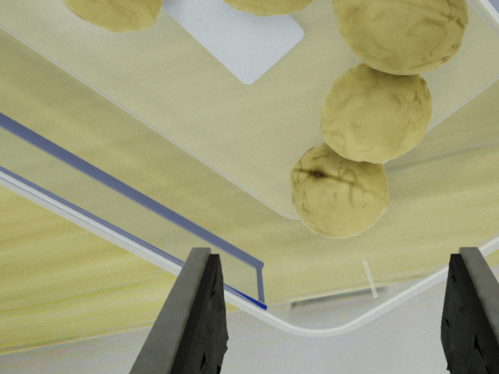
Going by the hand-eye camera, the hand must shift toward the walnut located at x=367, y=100 up.
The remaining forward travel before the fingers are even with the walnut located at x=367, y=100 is 72 millimetres.
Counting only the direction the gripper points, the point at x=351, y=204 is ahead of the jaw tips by 75 millimetres.
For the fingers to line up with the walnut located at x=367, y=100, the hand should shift 12 millimetres to the right.
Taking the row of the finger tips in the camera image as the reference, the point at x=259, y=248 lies above it.
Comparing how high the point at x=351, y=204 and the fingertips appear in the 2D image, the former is higher.
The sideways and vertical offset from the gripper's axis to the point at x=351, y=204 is 8 millimetres to the right and 17 millimetres down.
